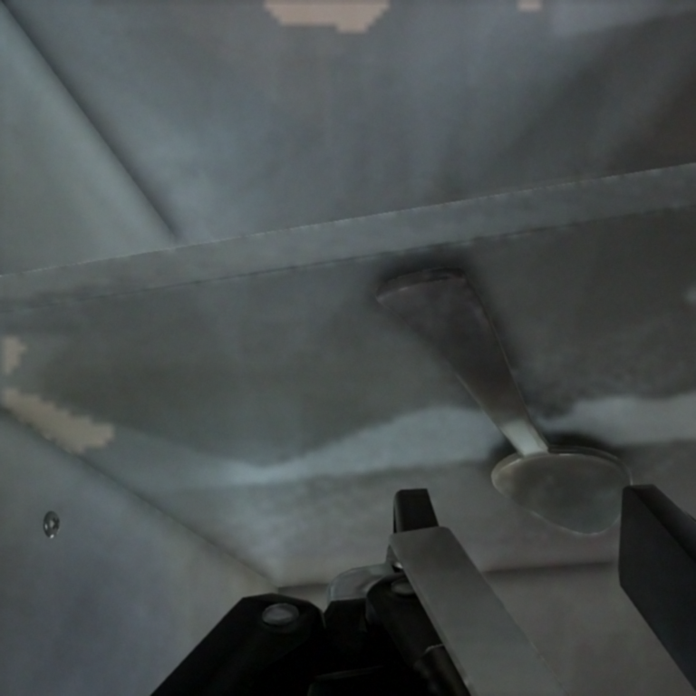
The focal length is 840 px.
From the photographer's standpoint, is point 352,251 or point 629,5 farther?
point 629,5

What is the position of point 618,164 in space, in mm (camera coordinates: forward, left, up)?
(302, -97, 66)

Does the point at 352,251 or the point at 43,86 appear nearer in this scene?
the point at 352,251

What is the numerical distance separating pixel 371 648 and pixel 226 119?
8.01 inches

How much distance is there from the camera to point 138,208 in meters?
0.304

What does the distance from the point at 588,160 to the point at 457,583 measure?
0.229m

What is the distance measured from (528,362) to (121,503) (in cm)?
14.1

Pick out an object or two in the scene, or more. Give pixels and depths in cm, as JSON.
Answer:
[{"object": "spoon", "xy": [452, 316], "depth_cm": 16.8}]

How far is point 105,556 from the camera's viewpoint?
9.82 inches

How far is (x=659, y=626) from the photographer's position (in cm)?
14.8

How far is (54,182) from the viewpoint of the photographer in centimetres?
24.8

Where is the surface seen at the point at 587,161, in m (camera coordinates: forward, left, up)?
(0.300, -0.086, 0.067)

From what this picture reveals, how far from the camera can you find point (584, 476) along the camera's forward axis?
0.258m

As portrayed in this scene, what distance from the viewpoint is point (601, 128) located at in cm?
28.5

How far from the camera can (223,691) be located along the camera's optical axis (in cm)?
9.8

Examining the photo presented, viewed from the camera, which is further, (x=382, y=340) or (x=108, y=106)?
(x=108, y=106)

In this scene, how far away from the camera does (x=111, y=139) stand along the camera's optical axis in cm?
28.3

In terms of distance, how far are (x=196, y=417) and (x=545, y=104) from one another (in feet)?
0.504
